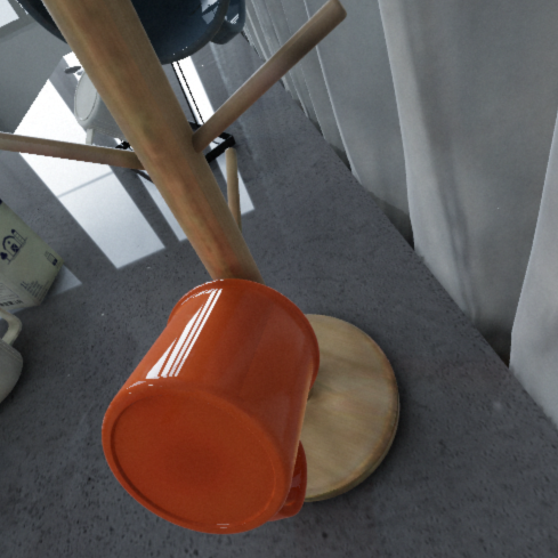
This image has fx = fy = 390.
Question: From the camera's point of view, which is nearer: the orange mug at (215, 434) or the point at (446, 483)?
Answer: the orange mug at (215, 434)

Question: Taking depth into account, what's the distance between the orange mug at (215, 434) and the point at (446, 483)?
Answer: about 17.2 centimetres

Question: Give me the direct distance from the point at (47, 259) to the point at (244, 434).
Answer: about 45.1 centimetres

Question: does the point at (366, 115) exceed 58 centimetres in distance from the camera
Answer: nope

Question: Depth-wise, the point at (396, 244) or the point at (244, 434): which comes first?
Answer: the point at (244, 434)

